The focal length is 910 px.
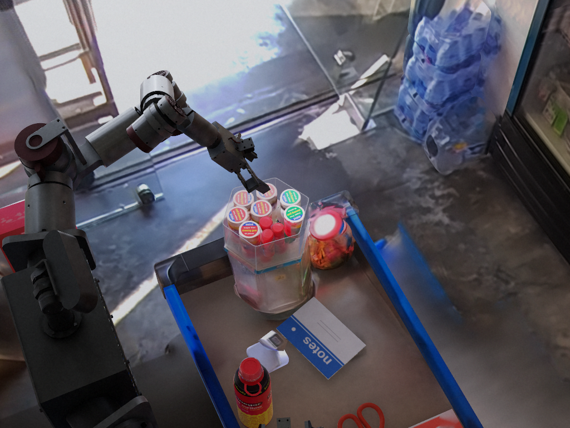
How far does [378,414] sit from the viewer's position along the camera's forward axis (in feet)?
7.20

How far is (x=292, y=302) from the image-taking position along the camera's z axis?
2.35 metres

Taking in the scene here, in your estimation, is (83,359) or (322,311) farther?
(322,311)

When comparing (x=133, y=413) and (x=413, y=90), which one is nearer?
(x=133, y=413)

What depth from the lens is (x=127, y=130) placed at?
1813mm

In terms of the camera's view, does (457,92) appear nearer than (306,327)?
No

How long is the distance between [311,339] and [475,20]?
4.657 ft

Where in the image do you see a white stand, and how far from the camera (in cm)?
[275,348], 214.3 cm

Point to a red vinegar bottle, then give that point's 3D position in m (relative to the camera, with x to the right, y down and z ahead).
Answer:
[261, 408], at (-0.054, 0.445, 2.082)

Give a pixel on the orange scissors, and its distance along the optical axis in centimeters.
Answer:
[359,417], 218.9 centimeters

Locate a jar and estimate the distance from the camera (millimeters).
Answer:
(344, 246), 2372 millimeters

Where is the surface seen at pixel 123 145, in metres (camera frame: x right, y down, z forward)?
(-0.356, -0.151, 2.009)

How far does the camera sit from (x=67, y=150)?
75.83 inches

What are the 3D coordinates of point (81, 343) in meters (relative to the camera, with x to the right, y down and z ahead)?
(-0.364, 0.231, 1.629)

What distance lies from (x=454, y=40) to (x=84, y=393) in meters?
2.05

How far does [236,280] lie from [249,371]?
0.41 m

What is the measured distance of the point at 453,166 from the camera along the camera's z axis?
3.52m

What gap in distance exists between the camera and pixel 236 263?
2.27 metres

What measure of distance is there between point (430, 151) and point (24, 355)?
87.49 inches

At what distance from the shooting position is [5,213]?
10.089ft

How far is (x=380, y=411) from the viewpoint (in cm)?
219.5
